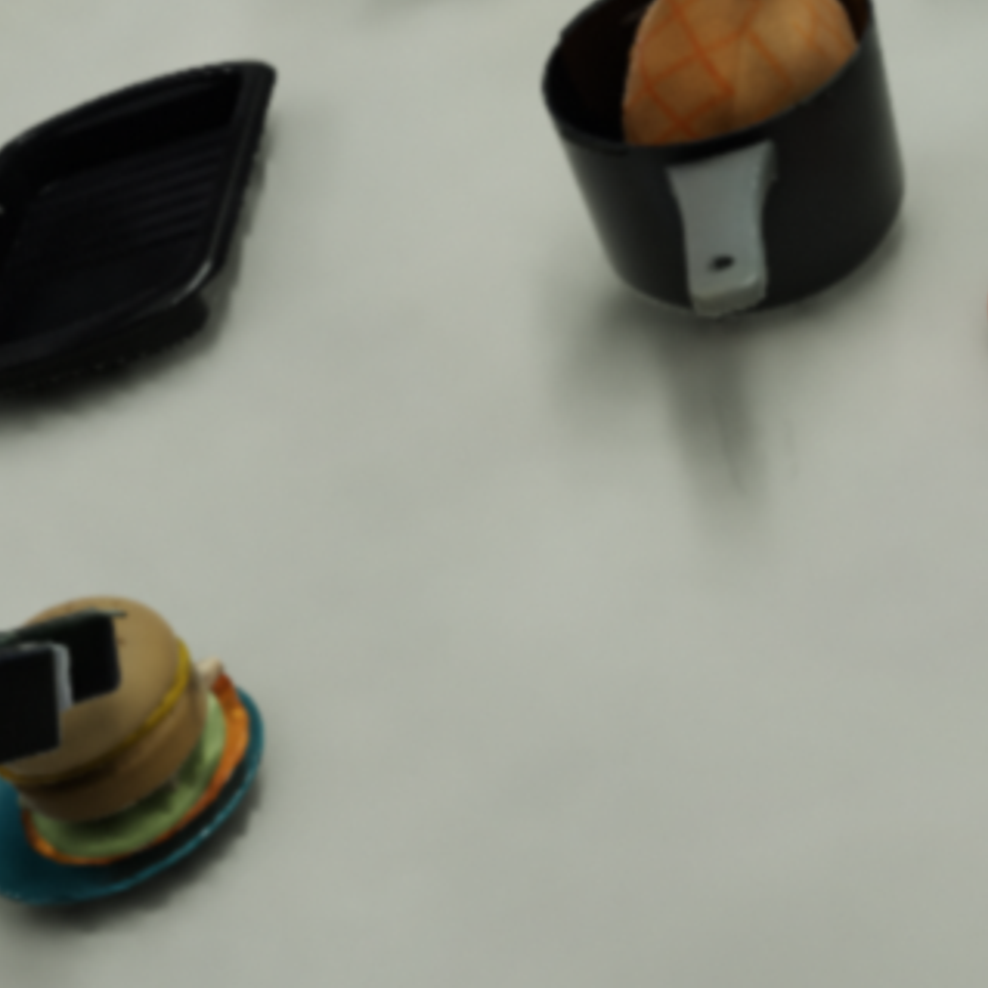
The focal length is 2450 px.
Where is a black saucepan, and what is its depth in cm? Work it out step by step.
Position in the image: (785, 193)
Edge pixels: (579, 190), (885, 72)
Apparent span = √((885 − 579)² + (190 − 72)²) = 328 px
Real span ≈ 10.7 cm
Distance = focal length × real span ÷ apparent span = 2450 × 10.7 ÷ 328 = 79.9 cm
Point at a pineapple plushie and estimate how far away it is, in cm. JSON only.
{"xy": [735, 60], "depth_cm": 80.6}
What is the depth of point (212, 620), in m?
0.83
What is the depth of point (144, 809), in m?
0.72
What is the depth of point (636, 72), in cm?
83.8
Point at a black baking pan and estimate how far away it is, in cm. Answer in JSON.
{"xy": [131, 243], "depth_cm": 111.4}
